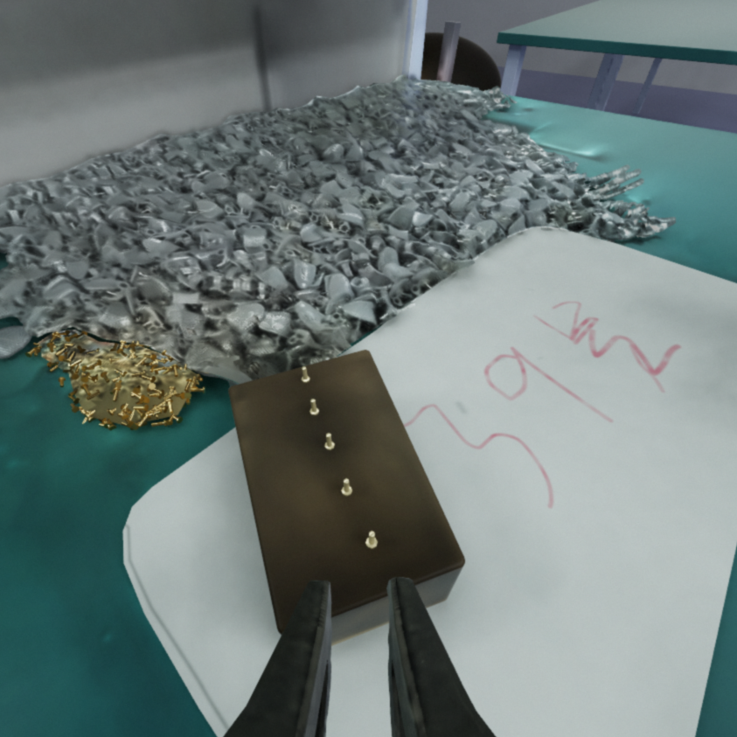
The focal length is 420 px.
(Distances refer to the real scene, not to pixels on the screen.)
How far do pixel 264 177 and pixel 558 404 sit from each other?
0.390m

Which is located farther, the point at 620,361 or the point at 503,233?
the point at 503,233

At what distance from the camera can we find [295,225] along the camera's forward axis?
37.8 cm

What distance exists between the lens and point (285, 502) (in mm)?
170

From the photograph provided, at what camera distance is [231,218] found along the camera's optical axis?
0.402 metres

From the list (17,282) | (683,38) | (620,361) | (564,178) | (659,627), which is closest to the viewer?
(659,627)

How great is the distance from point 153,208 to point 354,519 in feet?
1.380

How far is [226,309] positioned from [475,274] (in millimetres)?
211

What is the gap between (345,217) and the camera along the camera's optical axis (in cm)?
38.6

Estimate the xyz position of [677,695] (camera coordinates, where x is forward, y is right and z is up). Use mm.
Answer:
(165, 121, -129)

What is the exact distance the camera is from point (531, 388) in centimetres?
28.1

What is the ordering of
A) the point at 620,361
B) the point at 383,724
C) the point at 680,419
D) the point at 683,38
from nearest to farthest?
the point at 383,724 < the point at 680,419 < the point at 620,361 < the point at 683,38

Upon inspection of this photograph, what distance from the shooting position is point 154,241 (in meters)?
0.381

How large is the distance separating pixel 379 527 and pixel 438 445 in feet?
0.306

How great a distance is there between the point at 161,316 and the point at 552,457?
0.290 metres

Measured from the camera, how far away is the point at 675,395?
27.8cm

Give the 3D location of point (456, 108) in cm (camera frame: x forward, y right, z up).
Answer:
(70.8, 13.9, 41.7)

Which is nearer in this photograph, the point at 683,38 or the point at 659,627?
the point at 659,627

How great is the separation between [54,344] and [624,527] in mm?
386

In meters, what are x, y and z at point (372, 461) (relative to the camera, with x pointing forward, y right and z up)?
(0.185, 0.002, -0.042)

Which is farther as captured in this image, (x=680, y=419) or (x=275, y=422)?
(x=680, y=419)

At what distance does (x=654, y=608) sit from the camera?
0.187 meters

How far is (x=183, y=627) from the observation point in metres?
0.175
